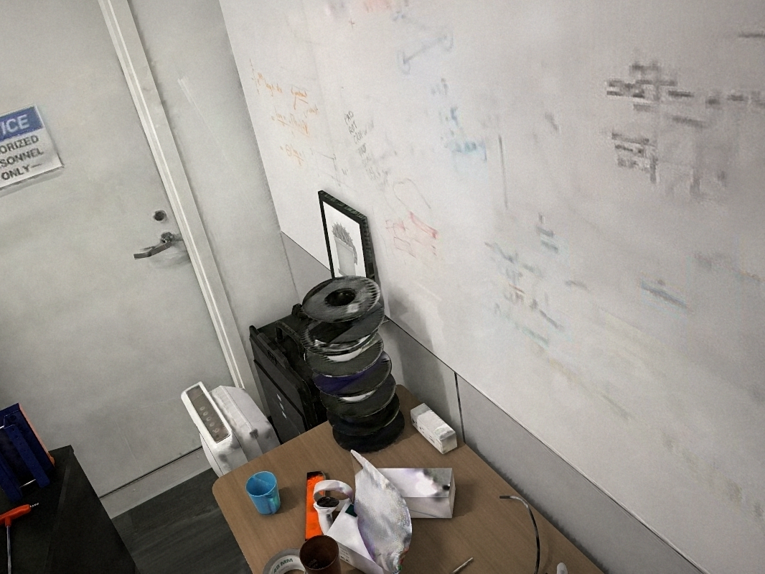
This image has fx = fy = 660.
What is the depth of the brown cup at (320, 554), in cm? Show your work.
Real size ≈ 8.6 cm
Edge pixels: (299, 554), (339, 554)
Apparent size = 339 − 299 = 40 px
Depth = focal length × real size ÷ apparent size = 660 × 8.6 ÷ 40 = 141.9 cm
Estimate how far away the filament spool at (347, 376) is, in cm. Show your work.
Real size ≈ 20.0 cm
Edge pixels: (317, 387), (391, 362)
Apparent size = √((391 − 317)² + (387 − 362)²) = 78 px
Depth = focal length × real size ÷ apparent size = 660 × 20.0 ÷ 78 = 169.2 cm
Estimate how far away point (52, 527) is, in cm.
143.3
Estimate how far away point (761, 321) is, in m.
0.807
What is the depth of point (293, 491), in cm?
169.4
